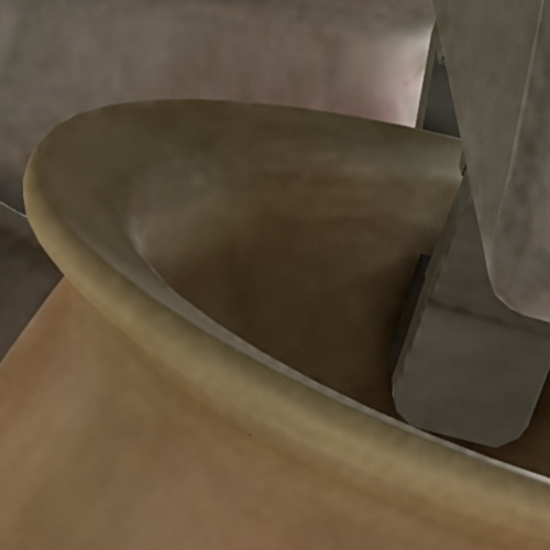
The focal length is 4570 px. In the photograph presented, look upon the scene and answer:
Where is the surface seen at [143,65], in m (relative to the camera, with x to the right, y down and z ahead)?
(-0.028, -0.045, 0.990)

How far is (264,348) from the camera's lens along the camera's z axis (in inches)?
23.19

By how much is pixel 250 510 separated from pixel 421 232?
4.01 inches

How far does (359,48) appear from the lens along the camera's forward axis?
997mm

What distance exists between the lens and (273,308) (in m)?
0.586

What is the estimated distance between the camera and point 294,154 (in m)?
0.576

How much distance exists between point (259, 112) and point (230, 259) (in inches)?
0.78

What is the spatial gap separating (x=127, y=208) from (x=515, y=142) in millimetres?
63

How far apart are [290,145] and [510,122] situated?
0.080 m

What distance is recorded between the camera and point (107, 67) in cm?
99.3

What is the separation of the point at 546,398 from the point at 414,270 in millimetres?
26

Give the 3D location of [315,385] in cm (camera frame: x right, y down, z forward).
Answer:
(0.4, 1.2, 48.4)

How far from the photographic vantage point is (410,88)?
100.8 centimetres

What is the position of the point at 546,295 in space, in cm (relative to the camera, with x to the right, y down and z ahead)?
(2.9, 0.2, 48.9)

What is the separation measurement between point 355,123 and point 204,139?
3.0 cm

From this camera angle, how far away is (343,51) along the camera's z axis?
3.264ft

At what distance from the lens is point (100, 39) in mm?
995

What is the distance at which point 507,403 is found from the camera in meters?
0.579
